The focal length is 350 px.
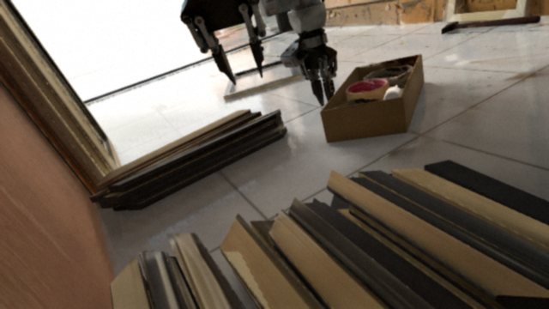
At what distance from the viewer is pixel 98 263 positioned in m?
0.42

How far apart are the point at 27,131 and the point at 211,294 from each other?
448mm

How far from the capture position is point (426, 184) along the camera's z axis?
41.1 cm

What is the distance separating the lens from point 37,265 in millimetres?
258

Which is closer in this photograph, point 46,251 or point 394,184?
point 46,251

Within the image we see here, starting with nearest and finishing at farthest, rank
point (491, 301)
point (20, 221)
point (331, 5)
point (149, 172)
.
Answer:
point (491, 301)
point (20, 221)
point (149, 172)
point (331, 5)

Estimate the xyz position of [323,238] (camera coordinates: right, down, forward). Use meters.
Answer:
(0.049, 0.083, 0.346)

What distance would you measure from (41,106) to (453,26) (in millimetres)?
1167

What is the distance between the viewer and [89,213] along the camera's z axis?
578 millimetres

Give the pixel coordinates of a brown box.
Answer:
[389,112]

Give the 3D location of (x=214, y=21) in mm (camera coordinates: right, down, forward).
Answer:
(-70, -153, 402)

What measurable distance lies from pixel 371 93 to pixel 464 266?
1.510ft

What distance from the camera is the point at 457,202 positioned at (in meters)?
0.37

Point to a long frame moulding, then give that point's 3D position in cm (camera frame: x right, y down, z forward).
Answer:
[269,118], at (-0.9, -7.1, 70.0)

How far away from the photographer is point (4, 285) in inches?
7.87

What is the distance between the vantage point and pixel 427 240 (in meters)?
0.29

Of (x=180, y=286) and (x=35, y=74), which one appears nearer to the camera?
(x=180, y=286)

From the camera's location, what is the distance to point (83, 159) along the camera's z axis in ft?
2.22

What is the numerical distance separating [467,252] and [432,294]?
0.04 m
